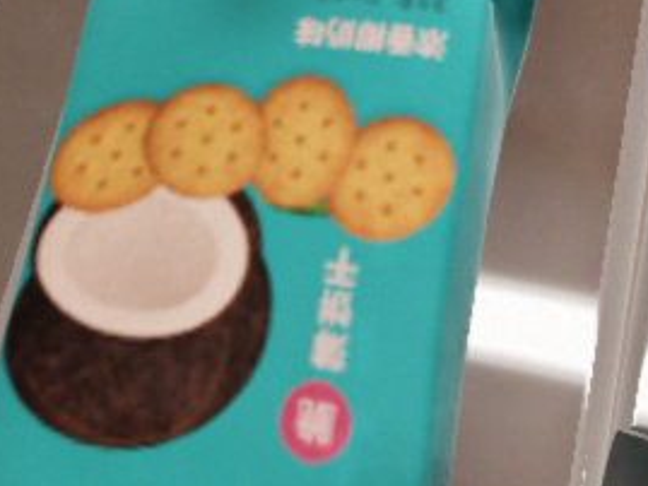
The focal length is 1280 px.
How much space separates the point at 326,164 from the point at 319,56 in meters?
0.013

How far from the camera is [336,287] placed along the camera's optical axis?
0.126 meters

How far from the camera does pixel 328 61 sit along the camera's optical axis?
136 mm

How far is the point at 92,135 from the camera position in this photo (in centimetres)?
14.0

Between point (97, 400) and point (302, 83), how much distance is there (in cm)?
3.9

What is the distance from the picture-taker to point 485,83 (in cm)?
13.9

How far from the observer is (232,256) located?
0.129 meters

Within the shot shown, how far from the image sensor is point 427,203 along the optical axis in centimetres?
12.9

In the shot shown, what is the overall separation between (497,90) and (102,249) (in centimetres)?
5.0

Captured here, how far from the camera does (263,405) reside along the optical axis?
123 mm

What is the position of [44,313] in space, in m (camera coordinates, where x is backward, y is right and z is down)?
(-0.133, -0.029, 0.007)

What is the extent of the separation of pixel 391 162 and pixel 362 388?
24 millimetres

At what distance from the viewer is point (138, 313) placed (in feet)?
0.425

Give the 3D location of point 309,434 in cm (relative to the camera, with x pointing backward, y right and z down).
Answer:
(-12.1, -0.1, 1.8)

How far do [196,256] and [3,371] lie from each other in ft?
0.078

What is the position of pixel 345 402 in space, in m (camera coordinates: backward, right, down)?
(-0.122, 0.002, 0.015)

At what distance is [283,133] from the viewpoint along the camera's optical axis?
0.133m
